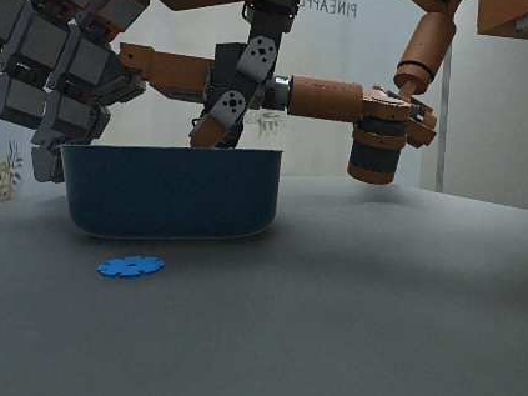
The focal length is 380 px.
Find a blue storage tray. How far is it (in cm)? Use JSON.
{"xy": [139, 174], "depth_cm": 24.5}
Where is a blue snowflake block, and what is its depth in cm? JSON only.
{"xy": [134, 267], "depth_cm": 19.5}
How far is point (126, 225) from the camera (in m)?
0.251
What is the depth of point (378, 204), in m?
0.477
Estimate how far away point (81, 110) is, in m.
0.344
